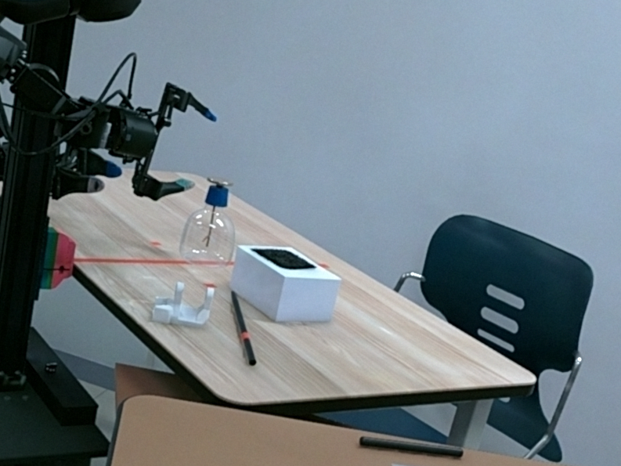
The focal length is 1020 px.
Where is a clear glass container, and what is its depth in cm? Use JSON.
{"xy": [211, 242], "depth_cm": 180.1}
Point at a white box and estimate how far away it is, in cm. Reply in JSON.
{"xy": [265, 291], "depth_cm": 166.1}
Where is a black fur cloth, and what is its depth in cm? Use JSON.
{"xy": [291, 260], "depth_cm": 169.4}
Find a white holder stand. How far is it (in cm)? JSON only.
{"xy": [196, 319], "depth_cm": 153.6}
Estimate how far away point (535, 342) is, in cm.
228.8
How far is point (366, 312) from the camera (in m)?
1.791
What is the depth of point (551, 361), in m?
2.258
